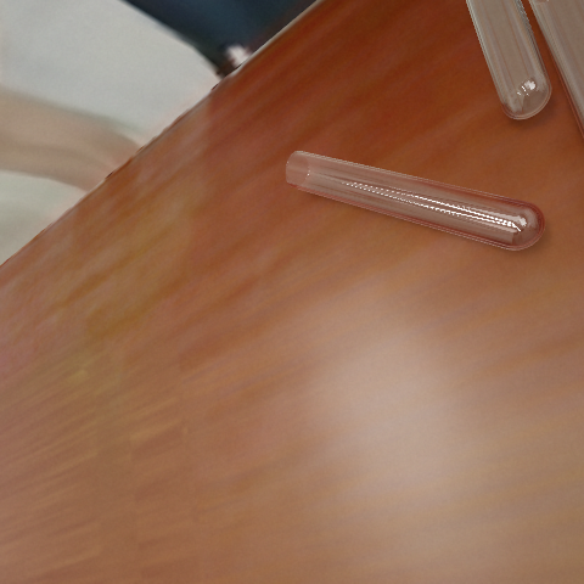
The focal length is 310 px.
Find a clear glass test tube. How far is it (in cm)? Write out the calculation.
Pixel: (333, 177)
Edges: (284, 173), (543, 230)
Apparent span = √((543 − 284)² + (230 − 173)²) = 265 px
Real span ≈ 7.3 cm
Depth = focal length × real span / apparent span = 310 × 7.3 / 265 = 8.5 cm
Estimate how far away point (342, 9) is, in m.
0.126
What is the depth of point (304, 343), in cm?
9.6
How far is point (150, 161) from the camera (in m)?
0.159
